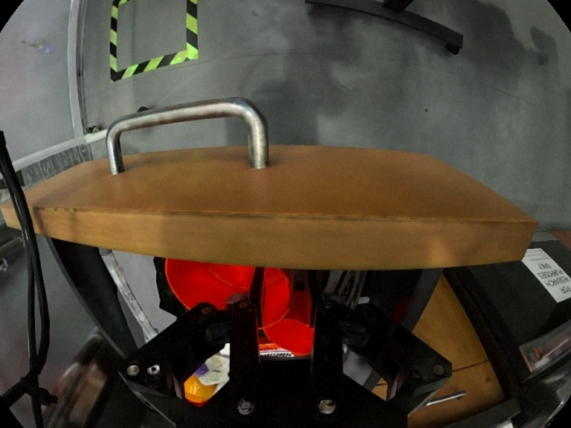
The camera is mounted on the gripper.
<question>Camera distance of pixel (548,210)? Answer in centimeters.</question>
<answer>77.9</answer>
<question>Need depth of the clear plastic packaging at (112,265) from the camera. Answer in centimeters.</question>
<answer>15.6</answer>
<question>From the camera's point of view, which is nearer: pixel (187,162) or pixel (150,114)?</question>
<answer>pixel (150,114)</answer>
